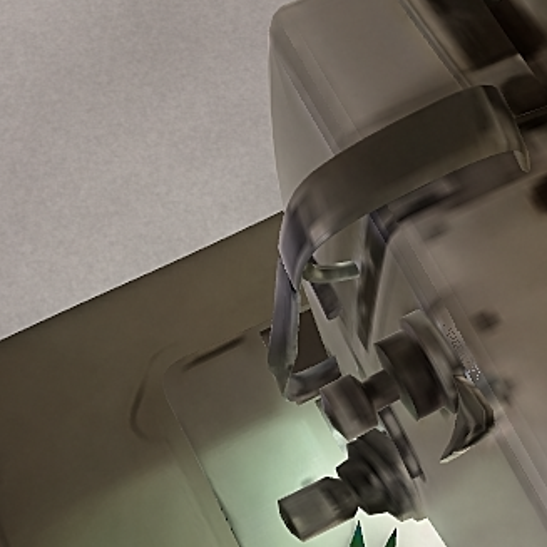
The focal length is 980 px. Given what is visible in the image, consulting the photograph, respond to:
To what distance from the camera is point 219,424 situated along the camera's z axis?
0.400 metres

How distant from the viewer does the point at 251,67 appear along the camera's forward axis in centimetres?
46.6

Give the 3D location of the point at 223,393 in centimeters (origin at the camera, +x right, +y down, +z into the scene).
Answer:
(-2.1, 5.0, 40.5)

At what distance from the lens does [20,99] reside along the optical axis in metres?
0.462

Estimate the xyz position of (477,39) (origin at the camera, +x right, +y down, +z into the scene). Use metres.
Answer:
(0.041, -0.046, 0.200)

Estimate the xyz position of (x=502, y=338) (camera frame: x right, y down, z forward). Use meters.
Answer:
(0.041, 0.012, 0.174)

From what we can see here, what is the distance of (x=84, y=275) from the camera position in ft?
1.392

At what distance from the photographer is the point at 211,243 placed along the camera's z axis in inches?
17.00

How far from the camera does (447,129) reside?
0.555 ft

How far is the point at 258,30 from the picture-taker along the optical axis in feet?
1.559

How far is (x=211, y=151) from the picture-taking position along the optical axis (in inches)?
17.65

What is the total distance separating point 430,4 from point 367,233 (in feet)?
0.158

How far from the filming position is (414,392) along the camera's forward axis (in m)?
0.174
